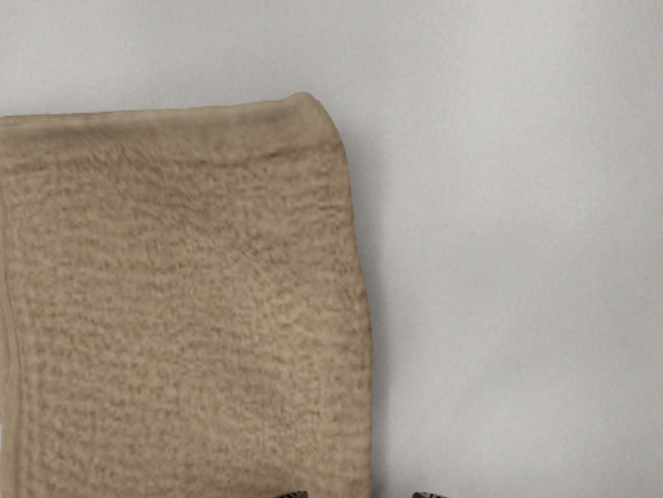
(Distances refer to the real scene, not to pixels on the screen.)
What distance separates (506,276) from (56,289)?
0.186 m

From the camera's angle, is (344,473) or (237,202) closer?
(237,202)

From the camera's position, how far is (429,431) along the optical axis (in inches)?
6.40

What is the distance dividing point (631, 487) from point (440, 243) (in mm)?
128

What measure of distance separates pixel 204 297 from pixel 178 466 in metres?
0.076

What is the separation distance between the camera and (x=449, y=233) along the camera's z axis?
0.154m

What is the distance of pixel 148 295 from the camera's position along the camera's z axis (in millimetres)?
155

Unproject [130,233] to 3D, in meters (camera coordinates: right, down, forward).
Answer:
(-0.083, -0.006, 0.151)

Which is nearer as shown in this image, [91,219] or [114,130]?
[114,130]

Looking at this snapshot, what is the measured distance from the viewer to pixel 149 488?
6.35 inches

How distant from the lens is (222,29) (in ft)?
0.497

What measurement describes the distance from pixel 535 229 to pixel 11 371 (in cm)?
23.2

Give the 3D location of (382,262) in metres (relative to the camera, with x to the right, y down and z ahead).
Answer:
(0.021, 0.006, 0.157)

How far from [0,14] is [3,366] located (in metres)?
0.154

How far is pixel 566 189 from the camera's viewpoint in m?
0.149

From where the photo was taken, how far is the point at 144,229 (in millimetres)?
150

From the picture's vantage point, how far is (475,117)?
0.487 ft

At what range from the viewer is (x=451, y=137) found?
15.0 centimetres

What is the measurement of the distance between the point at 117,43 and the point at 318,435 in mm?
185

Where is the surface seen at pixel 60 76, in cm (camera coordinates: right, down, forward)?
(-11.8, -7.5, 15.8)

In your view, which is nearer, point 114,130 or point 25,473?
point 114,130
